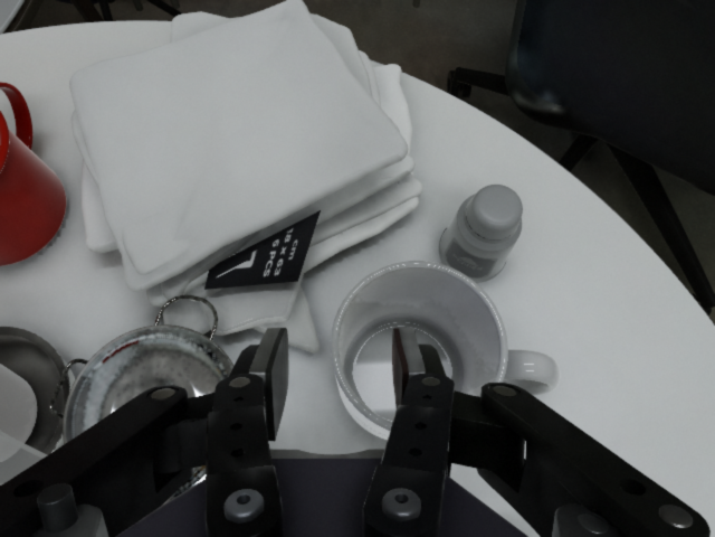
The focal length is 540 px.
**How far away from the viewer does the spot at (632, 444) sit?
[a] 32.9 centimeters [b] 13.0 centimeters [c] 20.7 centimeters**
a

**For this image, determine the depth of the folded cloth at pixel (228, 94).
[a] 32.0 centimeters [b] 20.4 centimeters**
a

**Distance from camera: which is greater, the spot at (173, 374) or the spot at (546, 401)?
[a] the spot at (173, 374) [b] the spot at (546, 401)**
b

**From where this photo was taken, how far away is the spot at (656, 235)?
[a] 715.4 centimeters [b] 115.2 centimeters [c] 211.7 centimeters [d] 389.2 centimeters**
b

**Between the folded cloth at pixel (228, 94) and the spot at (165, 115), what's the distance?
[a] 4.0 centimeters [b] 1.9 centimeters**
a

